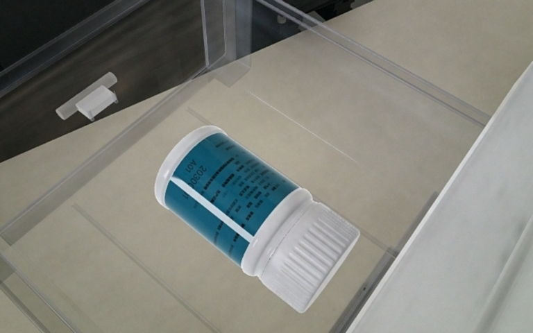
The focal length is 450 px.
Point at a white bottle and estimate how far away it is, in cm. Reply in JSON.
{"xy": [220, 197], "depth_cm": 15.4}
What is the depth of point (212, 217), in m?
0.15
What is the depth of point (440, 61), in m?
0.47
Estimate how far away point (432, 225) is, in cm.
10.6
